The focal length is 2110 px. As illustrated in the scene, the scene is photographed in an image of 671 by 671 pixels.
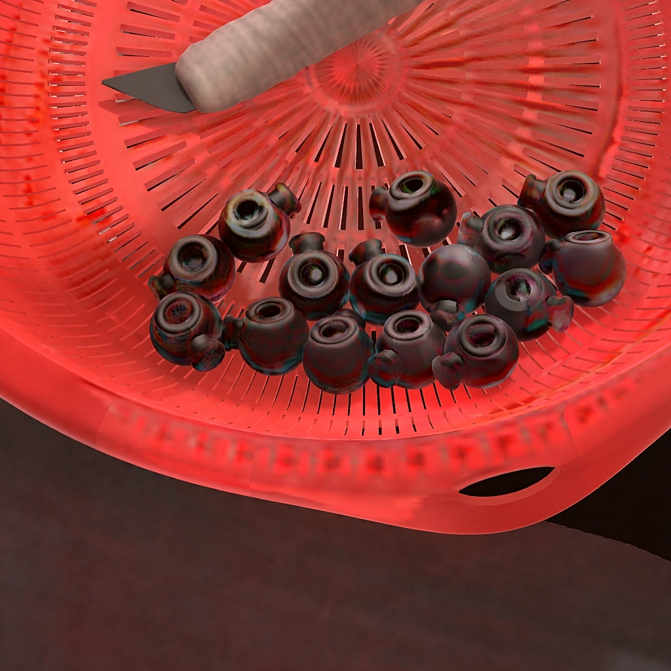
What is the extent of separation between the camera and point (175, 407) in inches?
17.51

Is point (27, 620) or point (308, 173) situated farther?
point (27, 620)

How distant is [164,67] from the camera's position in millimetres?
500

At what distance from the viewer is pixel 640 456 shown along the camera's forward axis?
998 mm

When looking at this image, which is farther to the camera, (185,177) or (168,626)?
(168,626)

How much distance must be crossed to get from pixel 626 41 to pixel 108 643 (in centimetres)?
21.7

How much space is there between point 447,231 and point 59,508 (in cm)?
16.7

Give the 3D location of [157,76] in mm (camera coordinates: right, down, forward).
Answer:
(-42, -61, 500)

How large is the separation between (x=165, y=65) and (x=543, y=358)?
114 mm

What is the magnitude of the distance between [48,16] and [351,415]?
0.126m

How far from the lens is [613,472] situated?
400 mm

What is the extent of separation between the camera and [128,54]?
1.687ft

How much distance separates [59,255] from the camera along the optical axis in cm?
49.0

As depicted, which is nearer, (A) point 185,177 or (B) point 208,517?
(A) point 185,177

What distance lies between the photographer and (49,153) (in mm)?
501

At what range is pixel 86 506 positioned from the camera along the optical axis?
592 mm

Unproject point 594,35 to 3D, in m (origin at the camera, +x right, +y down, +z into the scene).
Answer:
(0.062, -0.072, 0.508)

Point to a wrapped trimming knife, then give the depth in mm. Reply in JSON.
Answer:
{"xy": [286, 25], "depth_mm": 495}
